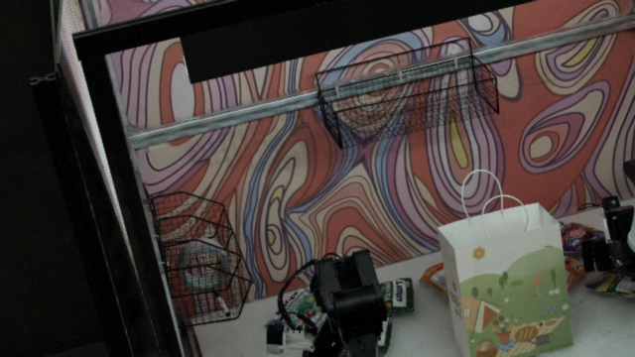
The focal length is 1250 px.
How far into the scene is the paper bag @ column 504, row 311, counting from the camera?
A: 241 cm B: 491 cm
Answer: A
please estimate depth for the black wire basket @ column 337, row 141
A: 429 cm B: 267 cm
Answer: B
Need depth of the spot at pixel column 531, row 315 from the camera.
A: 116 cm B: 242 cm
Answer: B
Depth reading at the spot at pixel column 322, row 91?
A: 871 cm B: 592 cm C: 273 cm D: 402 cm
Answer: C
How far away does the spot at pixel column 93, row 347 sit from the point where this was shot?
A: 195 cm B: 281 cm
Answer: B
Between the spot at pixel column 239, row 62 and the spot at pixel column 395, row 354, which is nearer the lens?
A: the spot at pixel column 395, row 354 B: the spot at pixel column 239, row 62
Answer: B
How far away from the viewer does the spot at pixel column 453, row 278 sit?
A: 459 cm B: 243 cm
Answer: B
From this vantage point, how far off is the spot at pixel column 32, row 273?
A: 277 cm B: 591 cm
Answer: A
